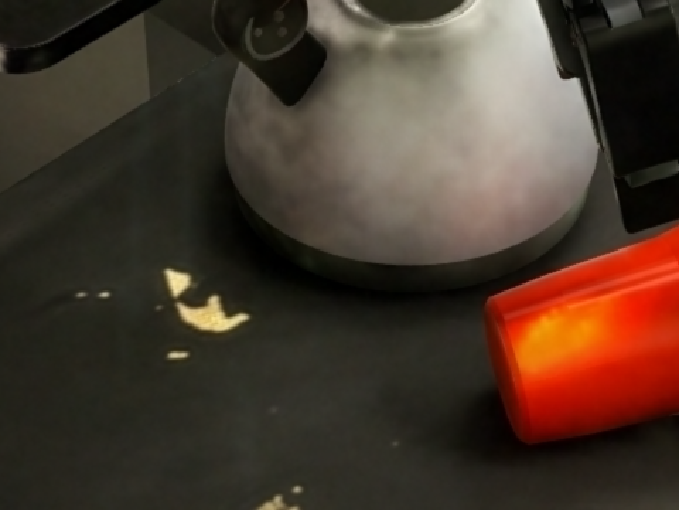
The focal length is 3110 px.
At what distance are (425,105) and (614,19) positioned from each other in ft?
0.659

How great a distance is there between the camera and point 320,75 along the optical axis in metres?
1.089

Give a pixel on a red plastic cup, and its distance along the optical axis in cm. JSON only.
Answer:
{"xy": [594, 370], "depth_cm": 102.7}

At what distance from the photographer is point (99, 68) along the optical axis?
241.2cm

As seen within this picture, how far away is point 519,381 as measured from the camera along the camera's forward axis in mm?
1028

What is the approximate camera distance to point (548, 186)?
110.4 cm

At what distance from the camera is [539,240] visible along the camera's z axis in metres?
1.116

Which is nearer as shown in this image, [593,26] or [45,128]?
[593,26]

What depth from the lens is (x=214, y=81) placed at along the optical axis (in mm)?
1209

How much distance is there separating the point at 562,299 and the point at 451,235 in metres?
0.072

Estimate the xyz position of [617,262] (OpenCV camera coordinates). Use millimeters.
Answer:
(93, 3, 1043)

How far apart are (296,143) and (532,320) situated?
118mm

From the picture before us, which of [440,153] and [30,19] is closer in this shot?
[440,153]

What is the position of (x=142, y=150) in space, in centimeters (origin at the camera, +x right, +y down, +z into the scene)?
(-7.5, -3.9, 117.8)

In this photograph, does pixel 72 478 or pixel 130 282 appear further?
pixel 130 282

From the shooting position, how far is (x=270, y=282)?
1.123 meters

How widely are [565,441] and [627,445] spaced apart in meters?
0.021

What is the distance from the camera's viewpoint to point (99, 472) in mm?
1054
